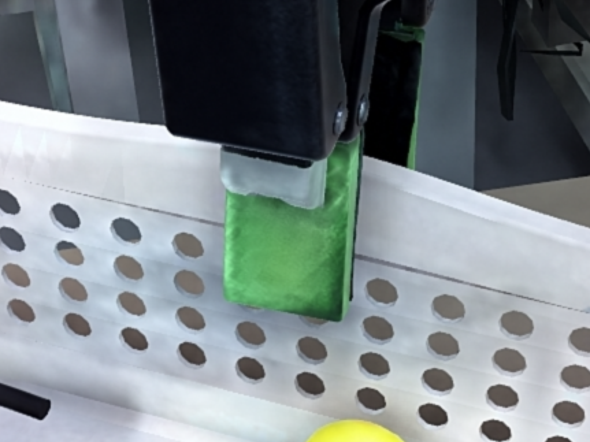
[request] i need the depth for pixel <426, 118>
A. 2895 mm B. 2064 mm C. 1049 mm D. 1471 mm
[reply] D. 1471 mm
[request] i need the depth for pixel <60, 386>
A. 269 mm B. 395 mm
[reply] B. 395 mm
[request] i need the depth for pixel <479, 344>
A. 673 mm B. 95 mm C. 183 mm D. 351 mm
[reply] D. 351 mm
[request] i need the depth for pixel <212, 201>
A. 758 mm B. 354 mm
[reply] B. 354 mm
